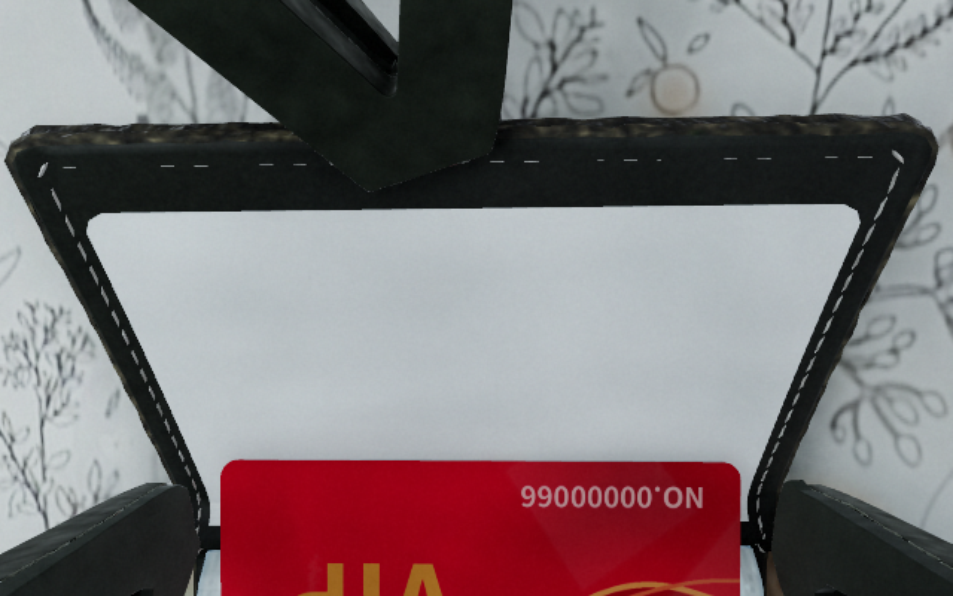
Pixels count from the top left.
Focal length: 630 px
[request] How far does pixel x=842, y=45 lie from the point of view of this shot?
[reply] 116 mm
[request] can u tell if pixel x=632, y=440 is left or right of gripper
[reply] Right
[request] What's the sideways correction so the jaws line up with pixel x=842, y=45?
[reply] Right: 66 mm
[request] would 20 mm of forward travel leave the gripper short of pixel x=632, y=440
(Y/N)
[reply] N
[request] what in-plane offset gets the end effector aligned with pixel x=9, y=254 in the wrist cam view
[reply] Left: 89 mm / up: 28 mm
[request] In the picture from the camera on the wrist, what's the up/down difference between pixel x=632, y=440 and the gripper's direction line?
[reply] Up: 7 mm
[request] Report the distance pixel x=9, y=254 lies ahead of the fingertips along the gripper's heading.
[reply] 38 mm
